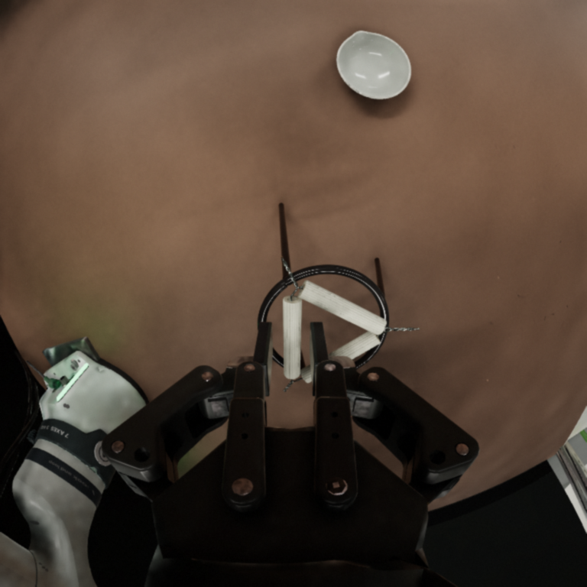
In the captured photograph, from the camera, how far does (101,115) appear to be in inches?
8.53

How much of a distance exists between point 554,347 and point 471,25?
0.492 m

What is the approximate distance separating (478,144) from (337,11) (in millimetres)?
195

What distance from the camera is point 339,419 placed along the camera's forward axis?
8.8 cm

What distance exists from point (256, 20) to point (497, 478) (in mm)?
1051

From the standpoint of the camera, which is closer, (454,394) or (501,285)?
(501,285)

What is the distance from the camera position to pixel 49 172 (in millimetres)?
237

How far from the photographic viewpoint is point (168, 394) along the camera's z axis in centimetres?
10.1

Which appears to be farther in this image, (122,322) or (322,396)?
(122,322)

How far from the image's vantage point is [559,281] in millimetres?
293

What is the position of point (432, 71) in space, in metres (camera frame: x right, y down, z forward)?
(0.136, -0.218, 0.200)

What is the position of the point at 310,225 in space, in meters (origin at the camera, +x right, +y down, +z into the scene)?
(0.017, -0.065, 0.273)

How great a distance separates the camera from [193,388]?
0.346 ft

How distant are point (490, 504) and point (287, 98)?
1.017m

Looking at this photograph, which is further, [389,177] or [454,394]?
[454,394]

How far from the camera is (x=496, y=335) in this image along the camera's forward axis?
0.330 metres

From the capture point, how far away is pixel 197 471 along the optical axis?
74 mm
